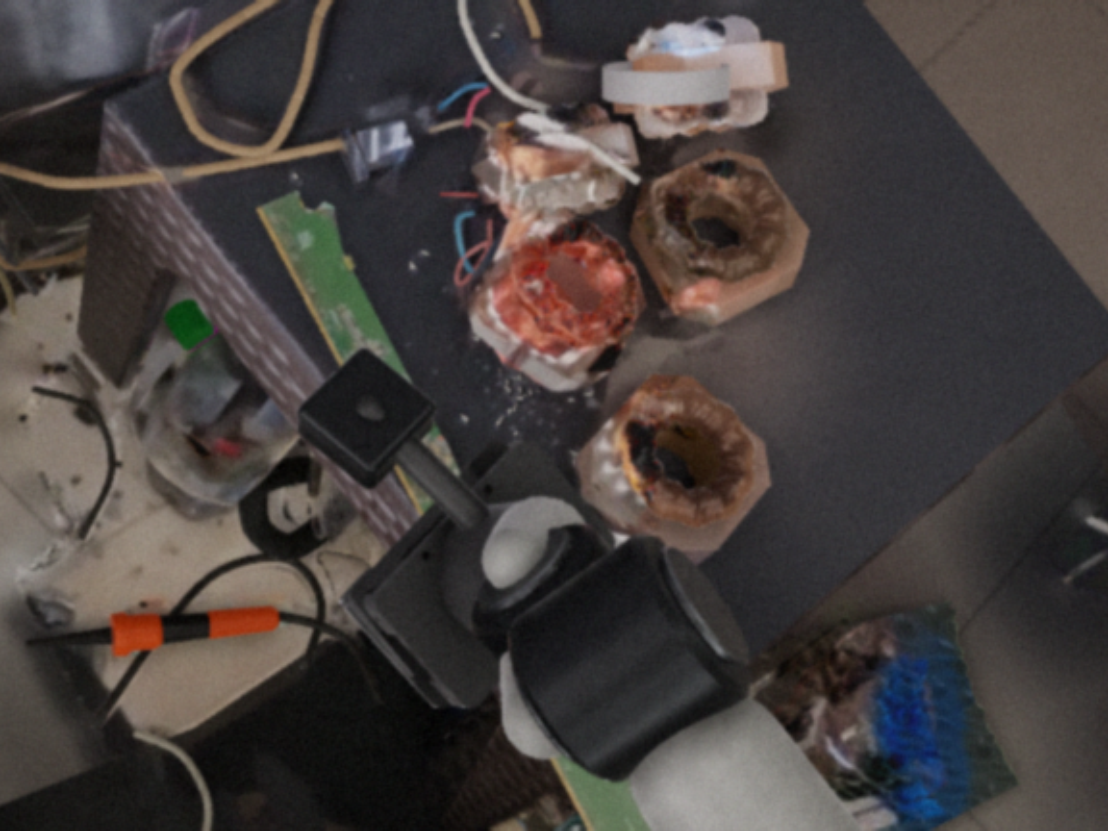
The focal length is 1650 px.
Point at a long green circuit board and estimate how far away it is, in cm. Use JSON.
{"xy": [324, 277], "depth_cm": 95.6}
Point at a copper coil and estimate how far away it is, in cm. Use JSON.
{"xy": [541, 306], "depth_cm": 91.1}
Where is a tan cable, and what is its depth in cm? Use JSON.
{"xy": [399, 145], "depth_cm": 97.5}
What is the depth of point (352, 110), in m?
0.992
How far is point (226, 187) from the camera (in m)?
0.957
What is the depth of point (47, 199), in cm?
118.0
